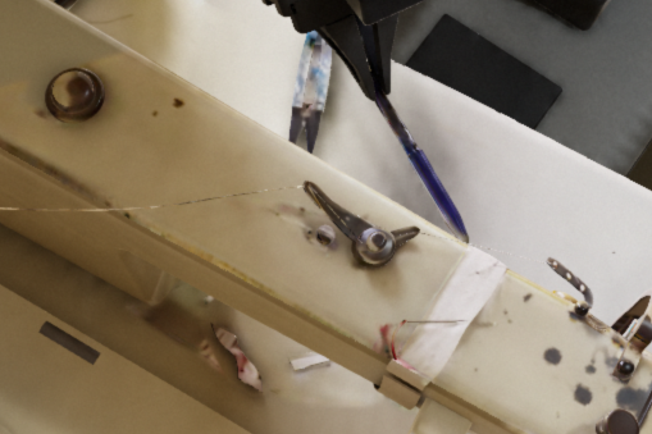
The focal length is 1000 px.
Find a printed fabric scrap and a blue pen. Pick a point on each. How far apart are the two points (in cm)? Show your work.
Printed fabric scrap: pixel (246, 373), depth ≈ 69.0 cm
Blue pen: pixel (424, 176), depth ≈ 69.7 cm
Offset in the image plane ≈ 18.4 cm
Depth offset = 69.7 − 69.0 = 0.7 cm
Distance = √(offset in the image plane² + depth offset²) = √(18.4² + 0.7²) = 18.4 cm
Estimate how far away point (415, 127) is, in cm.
74.8
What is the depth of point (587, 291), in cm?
49.6
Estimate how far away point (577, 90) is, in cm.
139.1
